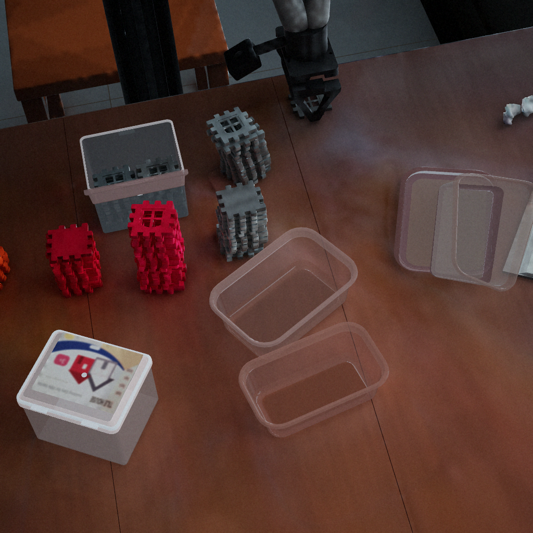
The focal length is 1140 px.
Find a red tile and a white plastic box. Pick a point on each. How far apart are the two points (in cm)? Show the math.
Red tile: pixel (161, 229), depth ≈ 131.5 cm
White plastic box: pixel (101, 377), depth ≈ 123.8 cm
Gap across the image ≈ 17.3 cm
Depth gap = 131.5 − 123.8 = 7.7 cm
Straight-line distance = √(gap across the image² + depth gap²) = √(17.3² + 7.7²) = 18.9 cm
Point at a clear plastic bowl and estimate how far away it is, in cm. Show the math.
Position in the image: (286, 274)
Opposite edges: (230, 332), (339, 249)
Apparent size = √((339 − 230)² + (332 − 249)²) = 137 px
Actual size ≈ 16.5 cm
Depth = focal length × actual size ÷ apparent size = 1140 × 16.5 ÷ 137 = 137.3 cm
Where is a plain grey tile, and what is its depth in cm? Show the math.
Position in the image: (239, 196)
Opposite edges: (219, 206), (262, 195)
Apparent size = √((262 − 219)² + (206 − 195)²) = 44 px
Actual size ≈ 5.3 cm
Depth = focal length × actual size ÷ apparent size = 1140 × 5.3 ÷ 44 = 137.3 cm
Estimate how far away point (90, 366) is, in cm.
124.8
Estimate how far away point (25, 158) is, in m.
1.578
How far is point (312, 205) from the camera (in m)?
1.492
